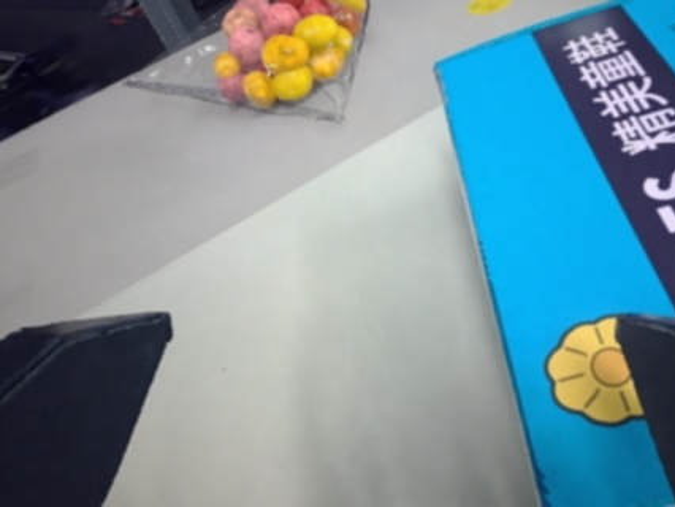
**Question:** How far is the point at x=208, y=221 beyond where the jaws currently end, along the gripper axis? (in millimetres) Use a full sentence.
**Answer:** Along where the gripper points, the separation between its tips and the point at x=208, y=221 is 308 mm.

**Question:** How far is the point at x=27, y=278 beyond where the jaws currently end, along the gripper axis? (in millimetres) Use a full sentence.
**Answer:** Along where the gripper points, the separation between its tips and the point at x=27, y=278 is 306 mm.

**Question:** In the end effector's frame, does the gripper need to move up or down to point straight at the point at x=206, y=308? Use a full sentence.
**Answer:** In the end effector's frame, the vertical direction toward the point at x=206, y=308 is down.

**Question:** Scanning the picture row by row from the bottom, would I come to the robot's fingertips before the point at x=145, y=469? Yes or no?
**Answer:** No.

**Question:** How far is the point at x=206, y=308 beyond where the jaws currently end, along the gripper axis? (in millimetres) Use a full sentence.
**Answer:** Along where the gripper points, the separation between its tips and the point at x=206, y=308 is 222 mm.

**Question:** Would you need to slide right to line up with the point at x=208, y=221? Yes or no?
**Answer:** no

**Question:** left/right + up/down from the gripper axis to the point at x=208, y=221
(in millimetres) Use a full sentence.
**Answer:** Aligning the claw with the point at x=208, y=221 in gripper coordinates takes 149 mm left and 79 mm down.

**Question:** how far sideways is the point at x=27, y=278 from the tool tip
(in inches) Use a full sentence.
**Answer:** The lateral move that lines the hand up with the point at x=27, y=278 is 11.7 in left.

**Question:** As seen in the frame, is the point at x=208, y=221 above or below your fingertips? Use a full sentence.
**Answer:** In the frame, the point at x=208, y=221 is above the fingertips.

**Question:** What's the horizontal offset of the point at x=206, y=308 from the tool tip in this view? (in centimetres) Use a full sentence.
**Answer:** Measured sideways from the fingers, the position of the point at x=206, y=308 is 12.5 cm left.

